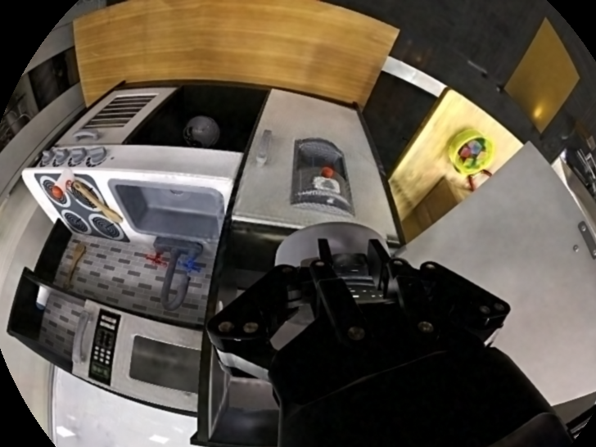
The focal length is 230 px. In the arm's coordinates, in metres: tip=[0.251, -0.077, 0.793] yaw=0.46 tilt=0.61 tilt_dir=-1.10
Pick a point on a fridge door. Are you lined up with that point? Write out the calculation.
Fridge door: pixel (281, 186)
Spot straight below the gripper: (316, 53)
Gap right in the image: about -0.072 m
Gap up in the image: about -0.115 m
Image right, in the arm's axes = (cos(yaw), sin(yaw)) = (cos(0.46), sin(0.46)) = (0.896, 0.444)
Image up, in the arm's axes = (-sin(yaw), cos(yaw)) = (-0.444, 0.896)
Move = gap right * image right + gap up * image up = -0.072 * (0.896, 0.444) + (-0.115) * (-0.444, 0.896) = (-0.013, -0.135) m
Goal = tip + move = (0.251, -0.077) + (-0.013, -0.135) = (0.238, -0.212) m
Distance to move = sqrt((-0.013)^2 + (-0.135)^2) = 0.136 m
Lined up (within 0.02 m)? 0.136 >= 0.02, so no
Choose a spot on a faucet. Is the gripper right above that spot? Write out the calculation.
Faucet: pixel (181, 291)
Spot straight below the gripper: (316, 53)
Gap right in the image: about -0.274 m
Gap up in the image: about -0.238 m
Image right, in the arm's axes = (cos(yaw), sin(yaw)) = (cos(0.46), sin(0.46)) = (0.896, 0.444)
Image up, in the arm's axes = (-sin(yaw), cos(yaw)) = (-0.444, 0.896)
Move = gap right * image right + gap up * image up = -0.274 * (0.896, 0.444) + (-0.238) * (-0.444, 0.896) = (-0.140, -0.335) m
Goal = tip + move = (0.251, -0.077) + (-0.140, -0.335) = (0.111, -0.412) m
Distance to move = sqrt((-0.140)^2 + (-0.335)^2) = 0.363 m
Lined up (within 0.02 m)? 0.363 >= 0.02, so no
